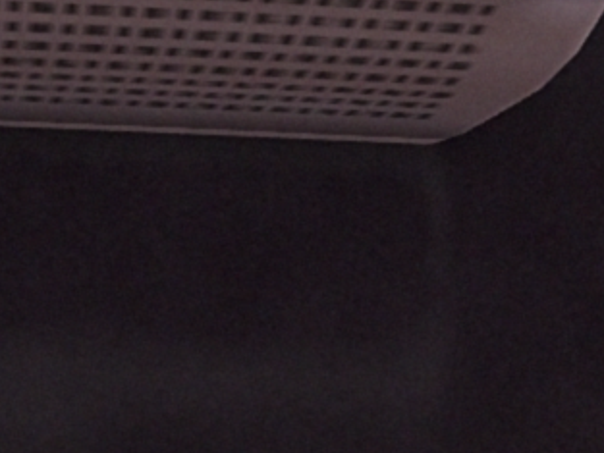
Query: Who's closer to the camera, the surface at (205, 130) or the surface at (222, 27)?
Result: the surface at (222, 27)
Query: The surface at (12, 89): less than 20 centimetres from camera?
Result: no
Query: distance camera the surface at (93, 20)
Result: 30.8 centimetres
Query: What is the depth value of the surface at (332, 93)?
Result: 34.4 centimetres
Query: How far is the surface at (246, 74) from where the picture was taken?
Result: 33.2 centimetres
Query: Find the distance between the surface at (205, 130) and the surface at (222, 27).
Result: 5.5 centimetres
